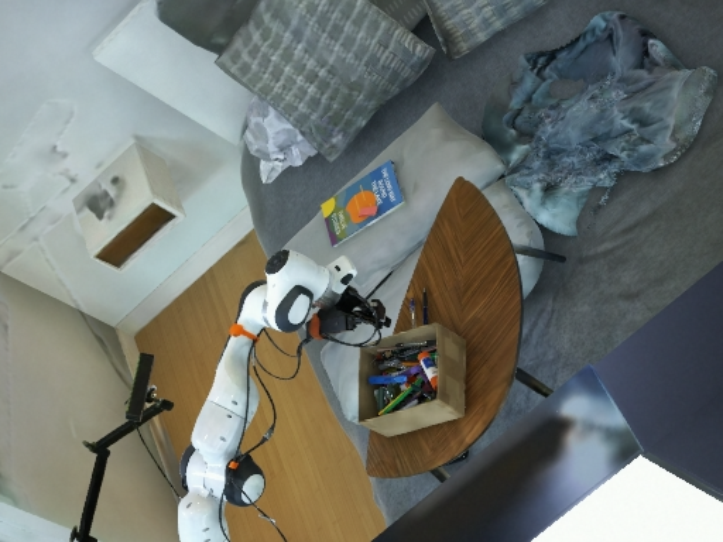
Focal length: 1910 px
### Distance from camera to the cardboard box located at (451, 376): does it exceed 7 feet?
Yes

### From the camera, how far is the surface at (630, 215)?
16.0 feet

### Range to the book located at (348, 205)?
17.1 feet

### Less than 7.3 feet between the lens and the crumpled blue-grey cloth located at (569, 137)?
No

